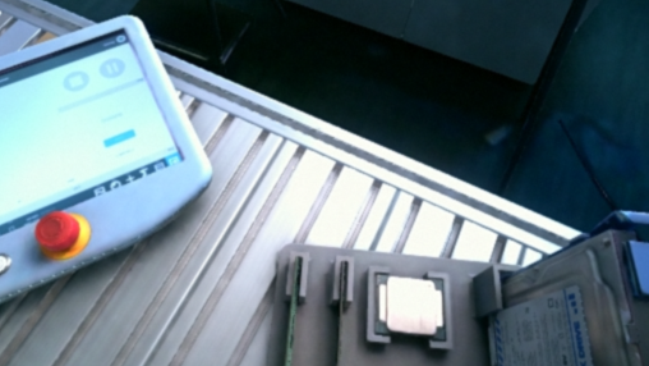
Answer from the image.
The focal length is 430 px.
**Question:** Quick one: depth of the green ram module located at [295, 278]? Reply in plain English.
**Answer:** About 32.6 cm.

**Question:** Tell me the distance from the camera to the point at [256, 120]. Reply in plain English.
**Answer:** Its depth is about 42.5 cm.

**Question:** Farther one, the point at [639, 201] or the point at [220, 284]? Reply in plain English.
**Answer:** That would be the point at [639, 201].

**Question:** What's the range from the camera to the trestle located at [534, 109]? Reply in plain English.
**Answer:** Approximately 108.7 cm.

